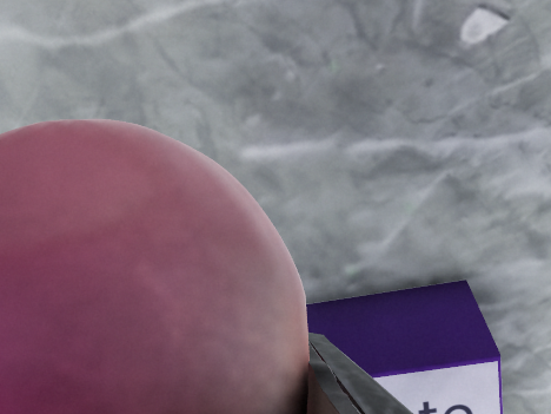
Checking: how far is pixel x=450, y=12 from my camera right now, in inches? Around 10.5 inches
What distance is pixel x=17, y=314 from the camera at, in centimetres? Around 10.3 centimetres
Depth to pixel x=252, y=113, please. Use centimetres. Around 27.4 centimetres
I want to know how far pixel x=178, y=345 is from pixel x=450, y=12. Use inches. Around 7.1 inches
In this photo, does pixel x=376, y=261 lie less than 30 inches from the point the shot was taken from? Yes
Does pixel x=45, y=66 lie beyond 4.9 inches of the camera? Yes
